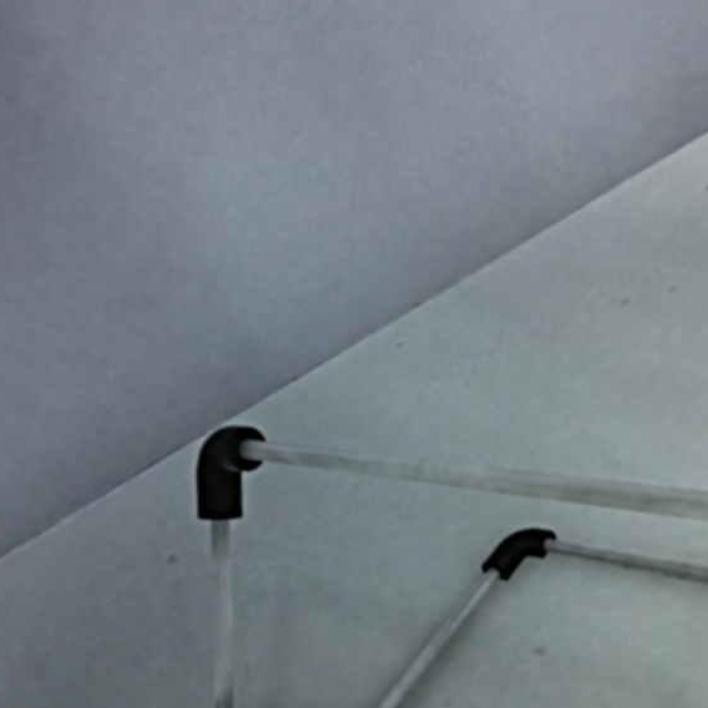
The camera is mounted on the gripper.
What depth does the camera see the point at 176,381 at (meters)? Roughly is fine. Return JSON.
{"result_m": 0.52}

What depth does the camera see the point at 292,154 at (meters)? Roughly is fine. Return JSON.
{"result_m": 0.51}

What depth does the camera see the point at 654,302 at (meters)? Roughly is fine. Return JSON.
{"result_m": 0.40}

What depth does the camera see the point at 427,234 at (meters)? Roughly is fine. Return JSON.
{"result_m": 0.55}

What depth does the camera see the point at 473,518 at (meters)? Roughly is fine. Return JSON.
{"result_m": 0.32}

